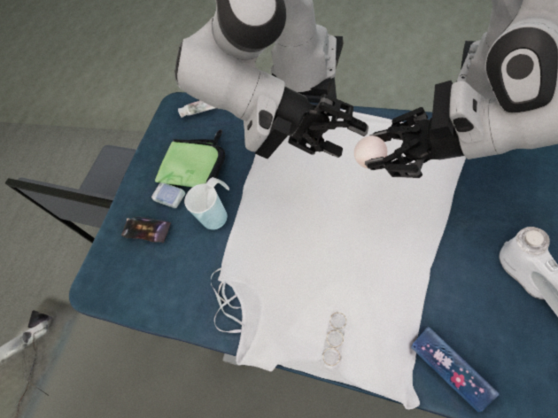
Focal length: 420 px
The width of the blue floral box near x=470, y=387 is 5 cm.
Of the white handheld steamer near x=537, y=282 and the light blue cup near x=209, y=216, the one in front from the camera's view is the white handheld steamer.
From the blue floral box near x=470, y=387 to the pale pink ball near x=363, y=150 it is 46 cm.
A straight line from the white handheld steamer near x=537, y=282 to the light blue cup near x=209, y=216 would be 68 cm long.
